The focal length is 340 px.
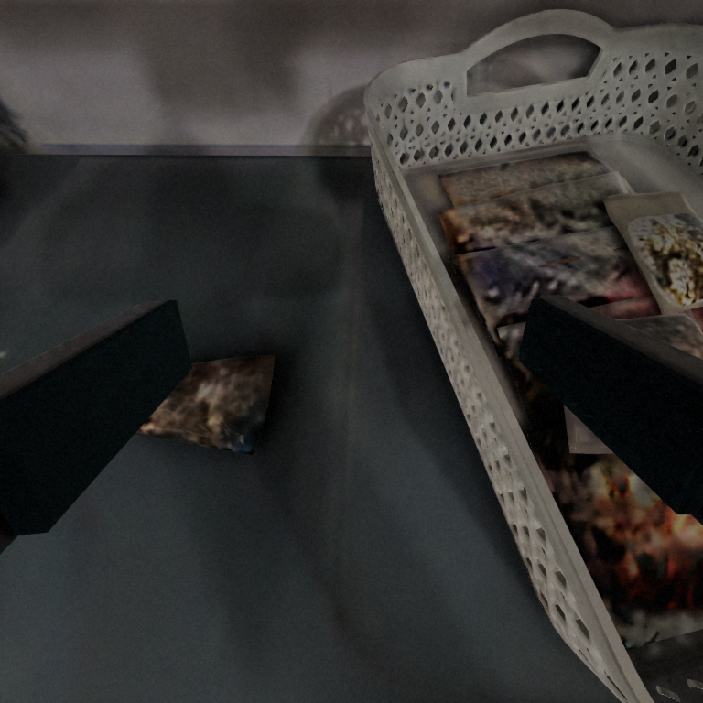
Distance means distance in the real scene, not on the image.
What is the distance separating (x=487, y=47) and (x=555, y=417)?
233mm

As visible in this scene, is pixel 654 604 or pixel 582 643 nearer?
pixel 582 643

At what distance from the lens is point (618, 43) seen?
0.234m

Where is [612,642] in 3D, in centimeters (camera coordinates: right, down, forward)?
(6.3, 7.0, 8.3)

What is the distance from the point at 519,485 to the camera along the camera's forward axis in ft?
0.398

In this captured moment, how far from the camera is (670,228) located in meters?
0.211

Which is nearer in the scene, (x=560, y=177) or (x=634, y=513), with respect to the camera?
(x=634, y=513)

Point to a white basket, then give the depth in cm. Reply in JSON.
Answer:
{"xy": [557, 572], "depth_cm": 11.0}

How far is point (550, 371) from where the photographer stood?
8.2 centimetres

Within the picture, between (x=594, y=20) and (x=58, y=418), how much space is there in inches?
13.59

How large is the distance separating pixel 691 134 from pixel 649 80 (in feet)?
0.166

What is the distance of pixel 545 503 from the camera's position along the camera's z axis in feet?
0.321

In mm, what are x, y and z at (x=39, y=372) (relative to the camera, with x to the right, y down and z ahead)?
(-49, 3, 54)

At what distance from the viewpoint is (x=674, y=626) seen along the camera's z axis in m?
0.131

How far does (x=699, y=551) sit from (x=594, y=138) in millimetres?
297

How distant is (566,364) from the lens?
0.250ft

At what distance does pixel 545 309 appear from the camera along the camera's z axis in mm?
84

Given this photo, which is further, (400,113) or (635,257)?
(400,113)
